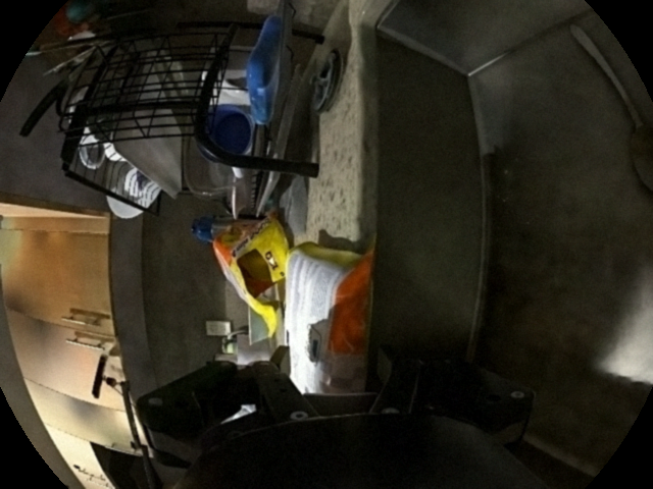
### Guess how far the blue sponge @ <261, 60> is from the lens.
15.3 centimeters

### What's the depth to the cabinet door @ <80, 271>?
55.5 centimeters

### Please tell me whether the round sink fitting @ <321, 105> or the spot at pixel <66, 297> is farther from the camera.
the spot at pixel <66, 297>

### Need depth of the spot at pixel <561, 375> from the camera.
11.3 centimeters

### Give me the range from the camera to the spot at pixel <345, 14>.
20.2 centimeters

